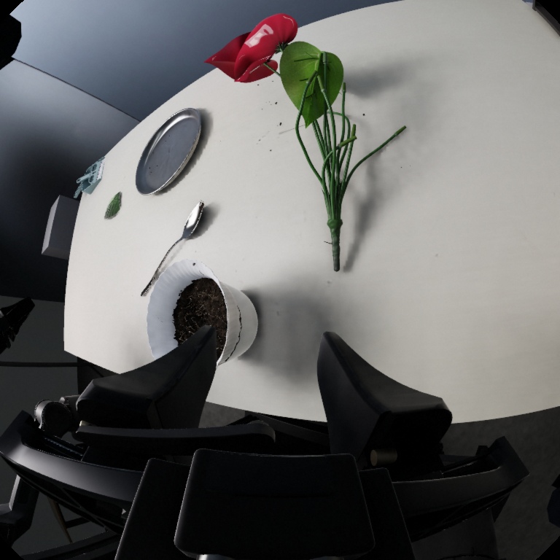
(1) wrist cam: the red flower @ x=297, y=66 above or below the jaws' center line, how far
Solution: 20.3 cm up in the wrist view.
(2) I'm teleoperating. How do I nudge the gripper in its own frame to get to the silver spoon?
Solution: 12.6 cm left, 2.6 cm up and 28.0 cm forward to get there.
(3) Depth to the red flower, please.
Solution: That's 20.0 cm.
